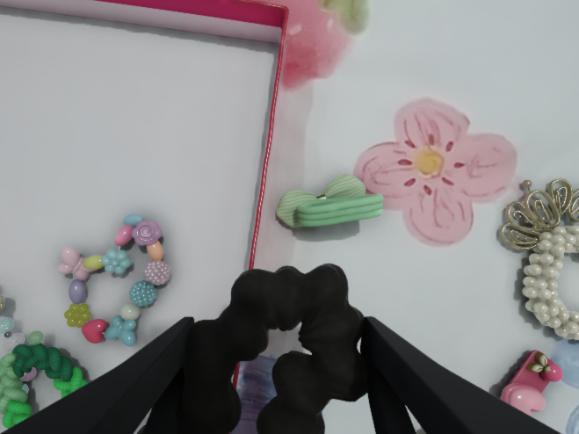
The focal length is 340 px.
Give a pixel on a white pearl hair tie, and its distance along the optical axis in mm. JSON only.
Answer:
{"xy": [560, 318], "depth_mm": 176}

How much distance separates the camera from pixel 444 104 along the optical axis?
7.67 inches

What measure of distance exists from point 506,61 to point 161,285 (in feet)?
0.739

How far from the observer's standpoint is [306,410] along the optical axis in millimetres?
96

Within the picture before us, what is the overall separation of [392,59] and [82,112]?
0.181 metres

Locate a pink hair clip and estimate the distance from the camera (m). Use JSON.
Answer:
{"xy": [531, 366], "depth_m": 0.175}

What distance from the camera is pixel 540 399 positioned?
0.559 feet

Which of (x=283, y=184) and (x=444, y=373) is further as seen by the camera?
(x=283, y=184)

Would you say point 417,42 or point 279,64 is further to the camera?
point 417,42

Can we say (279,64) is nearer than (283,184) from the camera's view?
Yes

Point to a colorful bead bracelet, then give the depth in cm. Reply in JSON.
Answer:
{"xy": [145, 233], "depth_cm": 16.9}

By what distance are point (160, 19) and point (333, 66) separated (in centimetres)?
10.3

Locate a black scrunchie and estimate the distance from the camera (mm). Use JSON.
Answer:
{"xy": [341, 323], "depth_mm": 101}

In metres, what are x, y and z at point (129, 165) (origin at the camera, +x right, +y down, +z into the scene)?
(-0.091, -0.029, 0.189)

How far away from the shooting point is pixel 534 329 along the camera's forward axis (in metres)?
0.187

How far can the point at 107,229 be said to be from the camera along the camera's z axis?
0.602 ft

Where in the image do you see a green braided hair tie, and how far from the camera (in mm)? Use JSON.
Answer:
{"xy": [25, 359], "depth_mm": 157}

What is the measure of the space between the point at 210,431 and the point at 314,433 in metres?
0.030

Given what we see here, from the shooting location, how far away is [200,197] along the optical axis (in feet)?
0.617

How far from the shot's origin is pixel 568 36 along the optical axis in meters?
0.191

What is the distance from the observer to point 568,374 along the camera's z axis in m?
0.183

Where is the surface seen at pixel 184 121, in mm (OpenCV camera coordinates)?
(-60, -55, 194)
